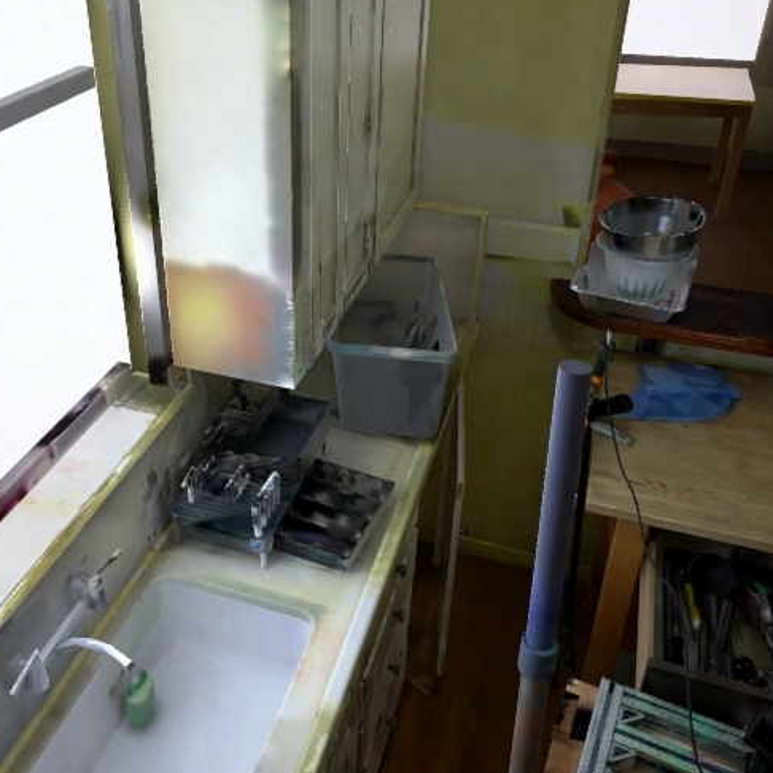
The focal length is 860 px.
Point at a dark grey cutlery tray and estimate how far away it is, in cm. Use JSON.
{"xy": [339, 520], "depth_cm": 172.2}
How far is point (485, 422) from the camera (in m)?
2.610
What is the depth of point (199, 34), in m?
1.308
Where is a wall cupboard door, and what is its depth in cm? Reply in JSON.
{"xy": [330, 110], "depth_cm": 147.3}
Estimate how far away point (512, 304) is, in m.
2.390
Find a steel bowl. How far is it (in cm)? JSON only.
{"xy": [630, 231], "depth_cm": 222.3}
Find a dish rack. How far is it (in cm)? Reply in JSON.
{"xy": [237, 482], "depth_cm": 170.1}
